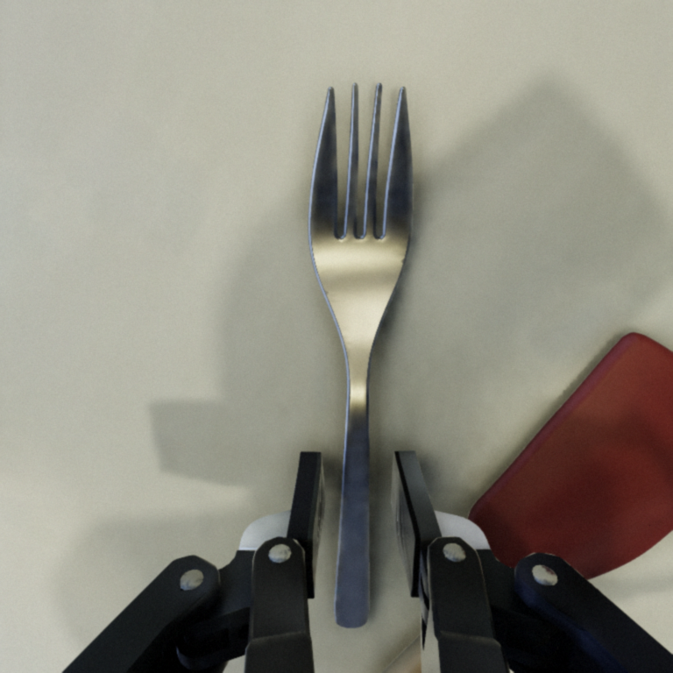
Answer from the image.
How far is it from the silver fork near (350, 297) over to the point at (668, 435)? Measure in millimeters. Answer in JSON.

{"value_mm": 105}

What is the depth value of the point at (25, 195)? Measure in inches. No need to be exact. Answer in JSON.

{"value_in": 5}

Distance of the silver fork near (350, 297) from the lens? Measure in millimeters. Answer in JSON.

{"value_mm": 121}

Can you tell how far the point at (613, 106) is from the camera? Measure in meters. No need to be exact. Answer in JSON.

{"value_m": 0.11}

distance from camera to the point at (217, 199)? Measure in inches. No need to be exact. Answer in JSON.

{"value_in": 5}

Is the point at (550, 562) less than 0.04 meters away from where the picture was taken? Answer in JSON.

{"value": false}

